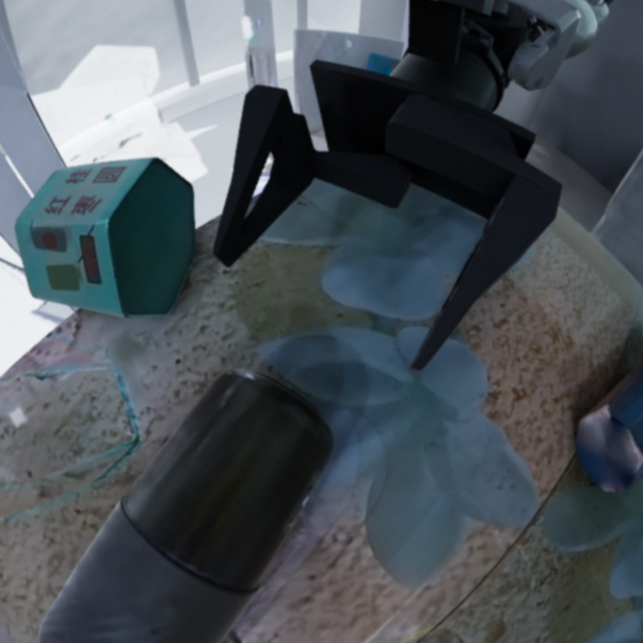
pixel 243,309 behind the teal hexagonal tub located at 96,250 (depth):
8 cm
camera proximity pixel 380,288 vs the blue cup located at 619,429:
the blue cup located at 619,429
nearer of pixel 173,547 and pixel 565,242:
pixel 173,547
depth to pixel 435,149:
11 cm
